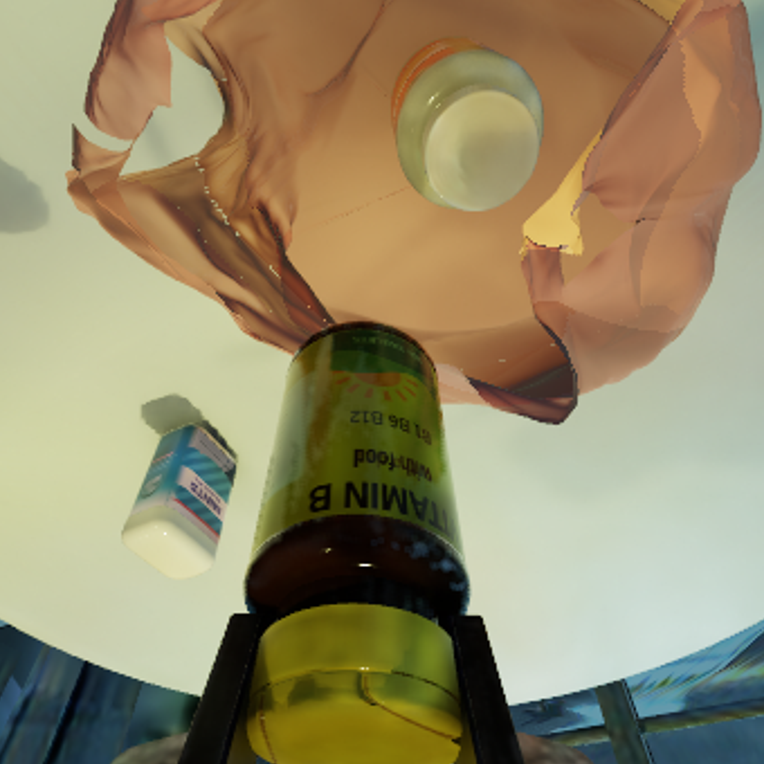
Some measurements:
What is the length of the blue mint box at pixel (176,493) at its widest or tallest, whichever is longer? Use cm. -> 9.5 cm
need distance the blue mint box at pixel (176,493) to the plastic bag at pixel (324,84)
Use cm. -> 24.8 cm
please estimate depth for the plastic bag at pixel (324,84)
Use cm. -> 24.1 cm
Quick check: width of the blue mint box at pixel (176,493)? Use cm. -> 5.9 cm
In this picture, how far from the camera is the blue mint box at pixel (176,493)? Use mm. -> 341 mm
